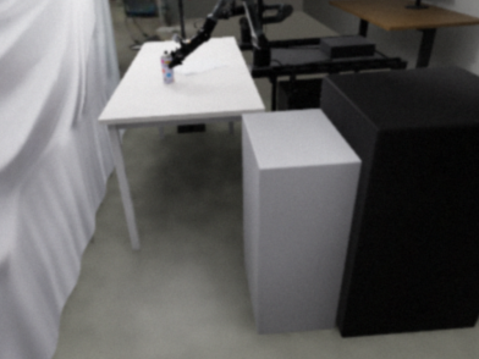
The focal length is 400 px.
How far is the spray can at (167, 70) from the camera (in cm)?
194.1
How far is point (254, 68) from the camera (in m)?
2.121
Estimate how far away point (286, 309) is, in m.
1.560
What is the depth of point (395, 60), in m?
2.202
